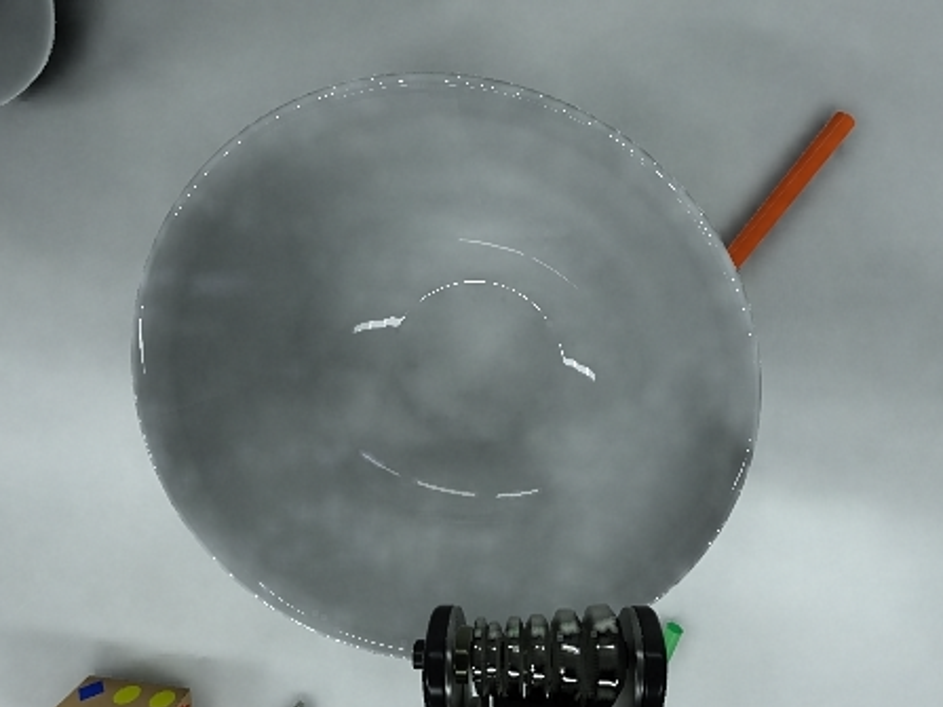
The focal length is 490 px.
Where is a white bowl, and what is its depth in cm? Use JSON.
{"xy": [545, 383], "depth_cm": 19.3}
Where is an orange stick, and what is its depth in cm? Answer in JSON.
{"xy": [813, 157], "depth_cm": 16.5}
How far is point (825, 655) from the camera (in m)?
0.243
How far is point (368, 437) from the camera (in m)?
0.189
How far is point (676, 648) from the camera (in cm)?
24.3
